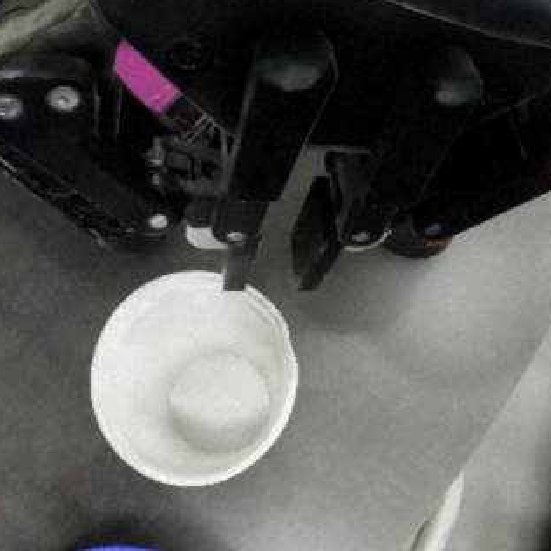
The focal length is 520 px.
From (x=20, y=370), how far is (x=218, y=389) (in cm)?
14.1

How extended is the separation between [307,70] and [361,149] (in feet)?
0.111

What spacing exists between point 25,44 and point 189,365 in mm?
219

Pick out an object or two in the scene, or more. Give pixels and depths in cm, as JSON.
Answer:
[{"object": "cup", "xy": [171, 372], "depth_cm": 26.4}]

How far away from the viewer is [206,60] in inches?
3.12

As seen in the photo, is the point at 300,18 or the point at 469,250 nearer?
the point at 300,18

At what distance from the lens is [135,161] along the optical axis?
0.375ft

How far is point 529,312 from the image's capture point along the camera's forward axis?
307 millimetres

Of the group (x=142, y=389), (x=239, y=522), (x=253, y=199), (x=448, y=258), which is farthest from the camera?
(x=448, y=258)

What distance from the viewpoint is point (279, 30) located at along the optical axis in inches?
2.74

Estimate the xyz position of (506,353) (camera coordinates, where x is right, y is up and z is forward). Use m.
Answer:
(0.144, -0.044, 0.298)

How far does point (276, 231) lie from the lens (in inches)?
13.09

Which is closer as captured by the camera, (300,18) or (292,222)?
(300,18)

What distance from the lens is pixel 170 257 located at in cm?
32.9

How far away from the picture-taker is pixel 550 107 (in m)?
0.094

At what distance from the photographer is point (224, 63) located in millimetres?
77

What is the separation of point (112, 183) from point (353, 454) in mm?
230

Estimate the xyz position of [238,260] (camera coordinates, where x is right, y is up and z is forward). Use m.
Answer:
(-0.010, 0.004, 0.144)
